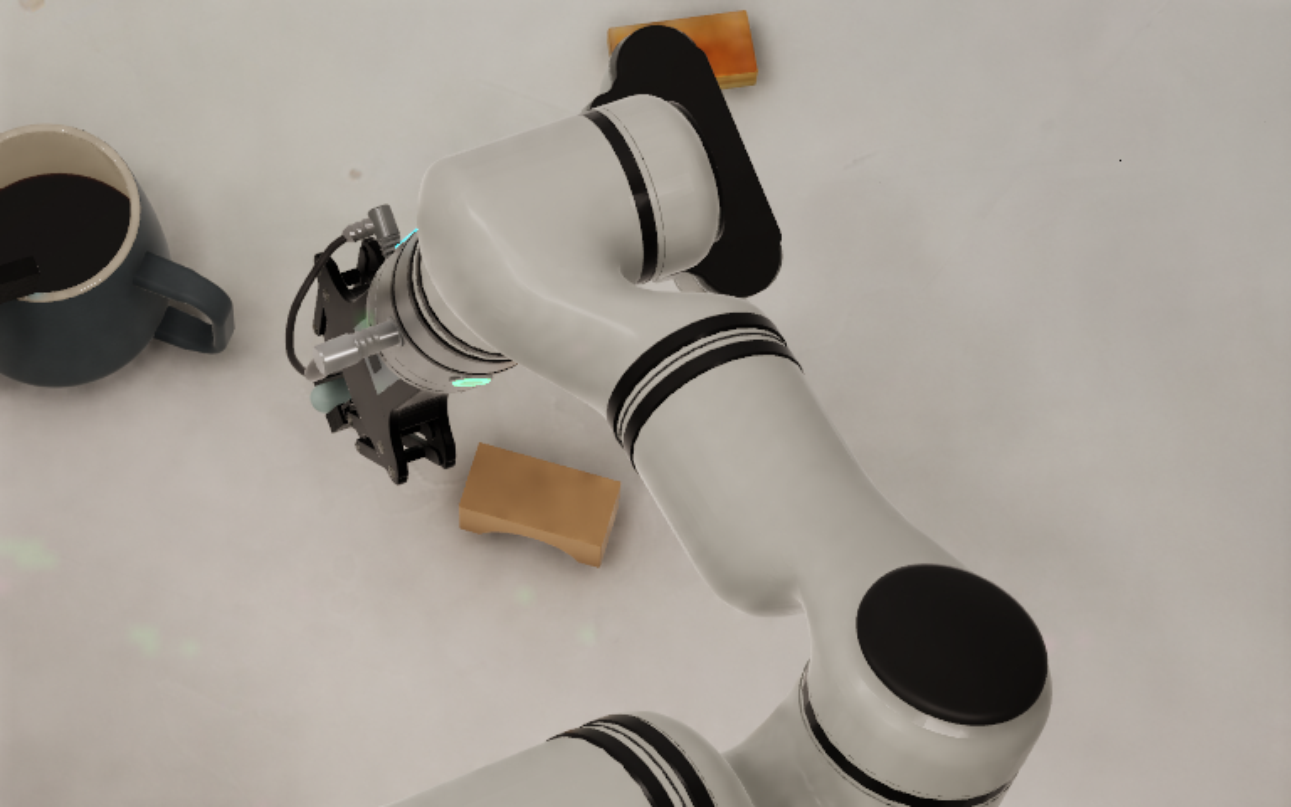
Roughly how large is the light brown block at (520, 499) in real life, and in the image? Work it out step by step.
Physical span ≈ 6.1 cm
Edge pixels: (465, 484), (613, 525)
Span in the image = √((613 - 465)² + (525 - 484)²) = 154 px
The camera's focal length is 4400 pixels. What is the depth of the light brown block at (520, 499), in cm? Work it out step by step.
Depth = focal length × physical span / span in the image = 4400 × 6.1 / 154 = 174.3 cm
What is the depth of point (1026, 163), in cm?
184.0
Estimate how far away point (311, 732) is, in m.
1.741
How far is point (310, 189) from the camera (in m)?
1.823
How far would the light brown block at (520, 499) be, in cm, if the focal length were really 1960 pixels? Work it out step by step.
Depth = focal length × physical span / span in the image = 1960 × 6.1 / 154 = 77.6 cm
